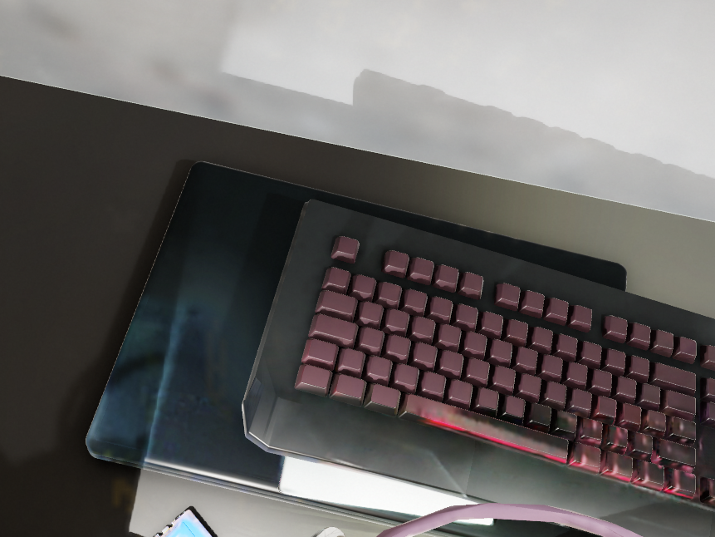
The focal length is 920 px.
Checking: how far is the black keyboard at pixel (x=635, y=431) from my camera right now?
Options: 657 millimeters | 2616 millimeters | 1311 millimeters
657 millimeters
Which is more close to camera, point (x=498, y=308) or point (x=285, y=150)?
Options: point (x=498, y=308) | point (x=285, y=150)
point (x=498, y=308)
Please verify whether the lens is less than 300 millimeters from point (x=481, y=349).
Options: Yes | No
No
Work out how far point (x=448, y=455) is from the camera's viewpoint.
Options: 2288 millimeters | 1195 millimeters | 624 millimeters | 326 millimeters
624 millimeters
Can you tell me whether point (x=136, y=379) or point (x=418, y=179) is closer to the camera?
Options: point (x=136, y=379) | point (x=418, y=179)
point (x=136, y=379)
